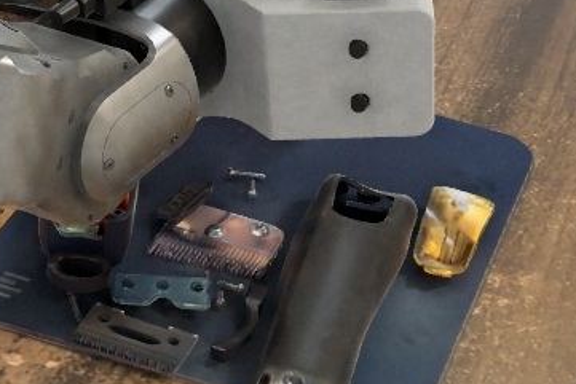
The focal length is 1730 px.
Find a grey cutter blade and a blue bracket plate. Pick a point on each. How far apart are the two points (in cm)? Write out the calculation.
Grey cutter blade: at (144, 351), depth ≈ 62.4 cm
Blue bracket plate: at (144, 295), depth ≈ 64.5 cm
Gap in the image plane ≈ 2.1 cm
Depth gap = 64.5 - 62.4 = 2.1 cm
Distance = √(gap in the image plane² + depth gap²) = √(2.1² + 2.1²) = 3.0 cm
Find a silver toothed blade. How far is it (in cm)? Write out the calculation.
Location: (230, 247)
Edges: (162, 226), (277, 252)
Apparent span = √((277 - 162)² + (252 - 226)²) = 118 px
Physical span ≈ 4.7 cm
Depth = focal length × physical span / apparent span = 1730 × 4.7 / 118 = 68.9 cm
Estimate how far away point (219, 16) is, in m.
0.572
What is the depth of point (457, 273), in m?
0.684
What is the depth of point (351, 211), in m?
0.710
